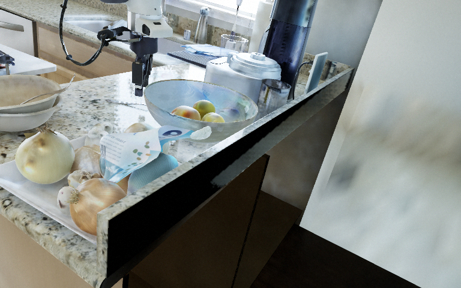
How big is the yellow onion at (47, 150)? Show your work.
Physical size ≈ 9.2 cm
Edges: (28, 179), (60, 133)
Size in the image = √((60 - 28)² + (179 - 133)²) = 56 px
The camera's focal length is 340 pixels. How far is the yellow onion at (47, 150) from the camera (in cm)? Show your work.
Distance = focal length · physical size / size in the image = 340 · 9.2 / 56 = 55.9 cm
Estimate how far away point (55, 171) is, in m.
0.57
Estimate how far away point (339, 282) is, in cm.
176.6
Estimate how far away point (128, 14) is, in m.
0.86
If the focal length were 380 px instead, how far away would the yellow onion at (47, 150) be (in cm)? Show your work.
Distance = focal length · physical size / size in the image = 380 · 9.2 / 56 = 62.4 cm
